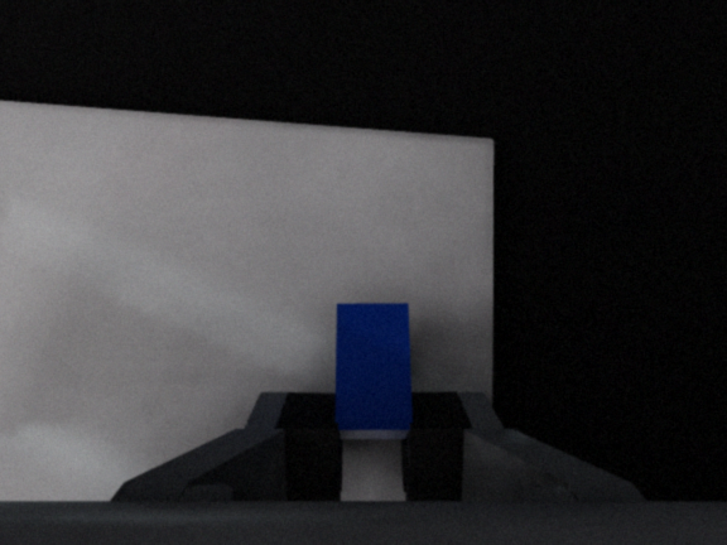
Input: Am I right that the spot at [684, 361] is closer to the camera than the blue rectangular block at [370, 380], or not? Return a boolean.
Output: False
Input: From the spot at [592, 371], how far is the blue rectangular block at [370, 380], in inches?
Output: Between the spot at [592, 371] and the blue rectangular block at [370, 380], the distance is 2.4 inches.
Input: What's the extra depth of the spot at [548, 100] beyond the spot at [212, 313], in inches?
Output: The difference in camera distance, the spot at [548, 100] minus the spot at [212, 313], is 1.2 inches.
Input: For this image, is the spot at [511, 398] less than 8.3 inches away from the camera? Return a boolean.
Output: True
Input: Are the camera and the spot at [530, 299] less than 3.2 inches apart? Return a boolean.
Output: False
Input: Estimate the distance from the camera to the spot at [224, 375]. Report lengths in inches.
Output: In this image, the depth of the spot at [224, 375] is roughly 4.5 inches.
Input: Could you tell me how far apart the spot at [530, 299] and the spot at [511, 398] really are, in inches?
Output: distance from the spot at [530, 299] to the spot at [511, 398] is roughly 0.9 inches
